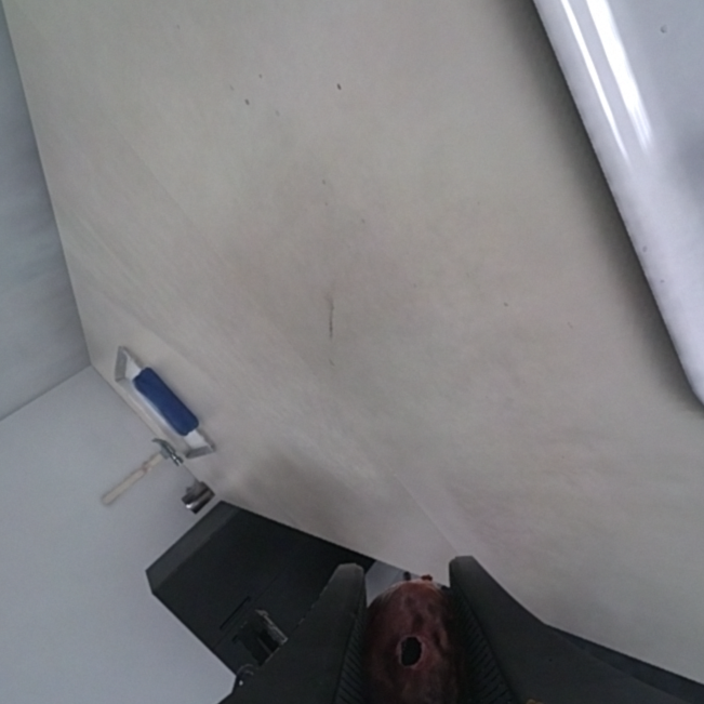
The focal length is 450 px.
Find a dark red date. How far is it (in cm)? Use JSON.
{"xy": [395, 703], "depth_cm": 8.4}
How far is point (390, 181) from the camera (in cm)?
21.3
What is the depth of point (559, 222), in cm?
17.2
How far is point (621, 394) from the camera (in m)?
0.20
